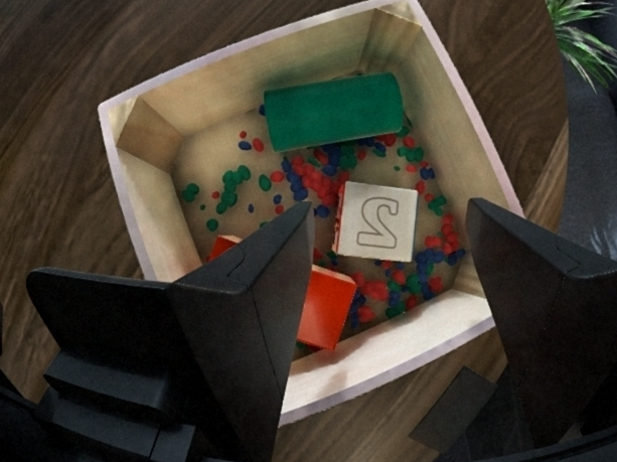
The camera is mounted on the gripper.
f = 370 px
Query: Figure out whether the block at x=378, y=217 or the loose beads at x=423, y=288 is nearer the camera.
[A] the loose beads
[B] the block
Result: B
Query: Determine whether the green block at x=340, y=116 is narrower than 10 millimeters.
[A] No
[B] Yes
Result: A
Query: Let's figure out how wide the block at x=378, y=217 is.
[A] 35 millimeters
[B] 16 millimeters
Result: A
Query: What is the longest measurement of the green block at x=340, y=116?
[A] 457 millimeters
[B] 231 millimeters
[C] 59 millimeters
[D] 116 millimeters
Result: C
